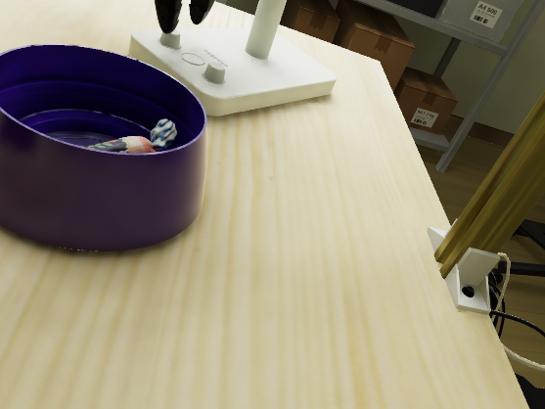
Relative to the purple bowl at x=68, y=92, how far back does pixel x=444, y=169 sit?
Close to 182cm.
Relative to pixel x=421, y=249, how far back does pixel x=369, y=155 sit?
Close to 7cm.
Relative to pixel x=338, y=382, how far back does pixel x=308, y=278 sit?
Close to 4cm.
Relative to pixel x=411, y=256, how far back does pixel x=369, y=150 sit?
Close to 8cm.
